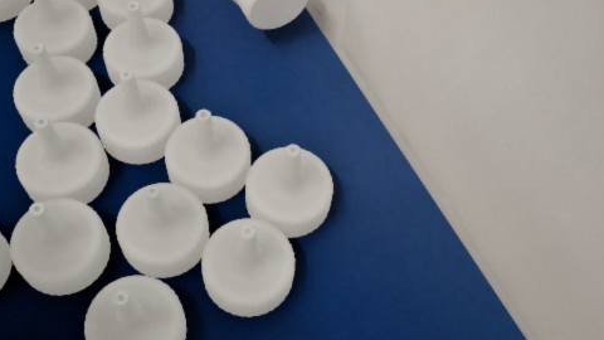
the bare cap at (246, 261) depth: 22.1 centimetres
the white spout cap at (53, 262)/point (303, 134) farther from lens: point (303, 134)
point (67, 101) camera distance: 25.6 centimetres
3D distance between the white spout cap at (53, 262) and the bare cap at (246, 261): 6.7 centimetres
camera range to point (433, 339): 23.5 centimetres
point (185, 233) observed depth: 23.2 centimetres
